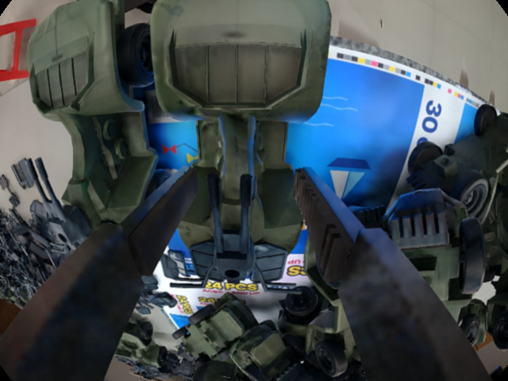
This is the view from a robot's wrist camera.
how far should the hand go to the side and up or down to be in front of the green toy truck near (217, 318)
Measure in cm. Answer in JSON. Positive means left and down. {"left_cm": 4.5, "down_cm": 22.1}
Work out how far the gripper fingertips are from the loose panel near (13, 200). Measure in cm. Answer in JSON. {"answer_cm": 43.8}
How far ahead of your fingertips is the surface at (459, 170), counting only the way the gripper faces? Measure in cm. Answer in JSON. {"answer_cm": 3.1}
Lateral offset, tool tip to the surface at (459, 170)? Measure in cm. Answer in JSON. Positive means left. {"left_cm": -18.1}
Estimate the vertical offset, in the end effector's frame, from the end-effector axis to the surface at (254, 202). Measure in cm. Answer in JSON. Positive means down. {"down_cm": 1.6}
